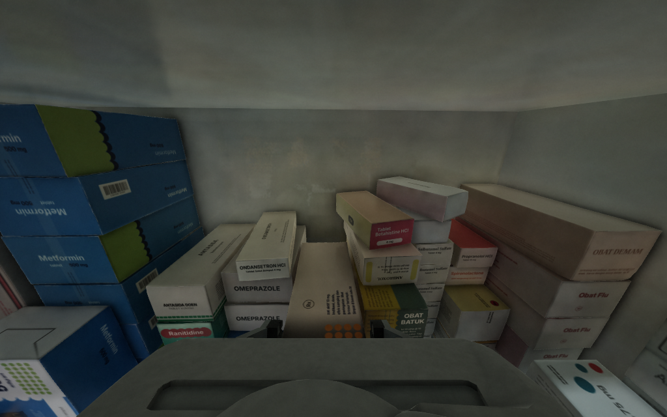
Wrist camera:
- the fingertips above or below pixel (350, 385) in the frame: Above
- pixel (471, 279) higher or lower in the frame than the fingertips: Higher
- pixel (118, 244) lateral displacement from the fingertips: Left 9.7 inches
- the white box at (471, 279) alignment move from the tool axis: Right 8.8 inches; up 0.3 inches
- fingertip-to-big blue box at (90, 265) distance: 10.9 inches
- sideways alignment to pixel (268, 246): Left 3.2 inches
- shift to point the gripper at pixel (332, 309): Right 0.2 inches; up 0.2 inches
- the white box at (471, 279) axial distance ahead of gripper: 5.3 inches
